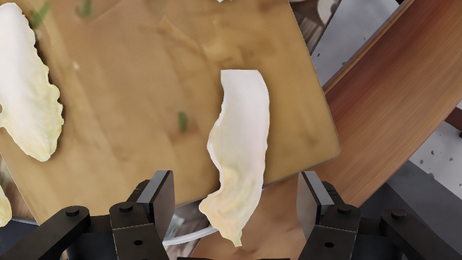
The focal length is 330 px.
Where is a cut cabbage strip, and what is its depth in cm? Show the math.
Pixel: (245, 124)
Edge pixels: (210, 153), (264, 160)
Size in the image = √((264 − 210)² + (160 − 153)²) = 54 px
Actual size ≈ 3.7 cm
Depth = focal length × actual size / size in the image = 330 × 3.7 / 54 = 22.6 cm
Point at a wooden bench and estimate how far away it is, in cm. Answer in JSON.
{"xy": [379, 132], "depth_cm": 52.2}
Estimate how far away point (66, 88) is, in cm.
21.9
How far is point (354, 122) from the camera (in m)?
0.520
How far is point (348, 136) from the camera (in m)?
0.526
